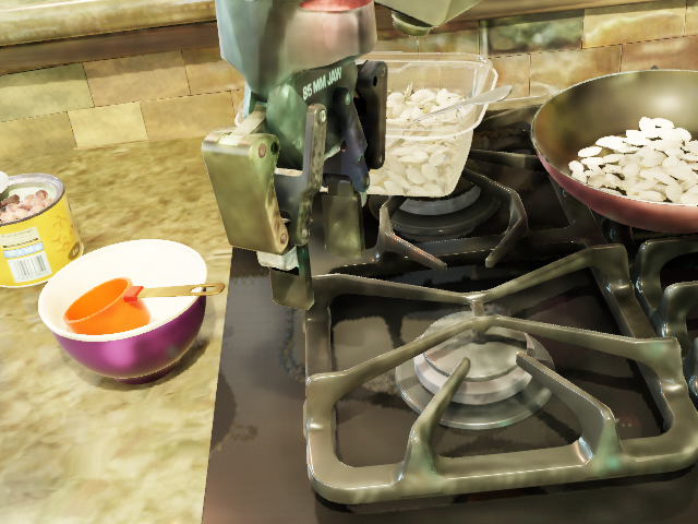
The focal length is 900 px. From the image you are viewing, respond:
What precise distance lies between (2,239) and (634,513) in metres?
0.512

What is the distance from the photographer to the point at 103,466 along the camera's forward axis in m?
0.565

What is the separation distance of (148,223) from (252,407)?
0.283 m

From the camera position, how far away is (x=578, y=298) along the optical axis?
65.3 cm

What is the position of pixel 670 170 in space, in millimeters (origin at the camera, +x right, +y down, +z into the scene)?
(228, -65, 641)

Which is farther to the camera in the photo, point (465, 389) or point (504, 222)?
point (504, 222)

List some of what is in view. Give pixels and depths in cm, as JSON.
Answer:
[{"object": "spoon", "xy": [494, 93], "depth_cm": 62.2}, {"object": "measuring cup", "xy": [113, 298], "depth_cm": 65.0}, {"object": "grate", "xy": [459, 473], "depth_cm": 49.3}, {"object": "pumpkin seeds", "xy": [641, 157], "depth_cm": 65.9}]

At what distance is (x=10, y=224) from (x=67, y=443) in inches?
8.36

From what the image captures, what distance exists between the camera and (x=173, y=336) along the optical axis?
0.588m

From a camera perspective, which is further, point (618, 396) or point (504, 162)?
point (504, 162)

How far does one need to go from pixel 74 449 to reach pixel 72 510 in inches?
2.07

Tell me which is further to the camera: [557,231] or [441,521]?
[557,231]

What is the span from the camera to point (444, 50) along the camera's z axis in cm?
91.7

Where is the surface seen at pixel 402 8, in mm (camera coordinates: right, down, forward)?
(20, -95, 337)

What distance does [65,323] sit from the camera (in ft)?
2.012

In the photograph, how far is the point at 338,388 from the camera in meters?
0.528

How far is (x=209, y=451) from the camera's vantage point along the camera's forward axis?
1.848 ft

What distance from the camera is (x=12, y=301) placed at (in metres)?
0.731
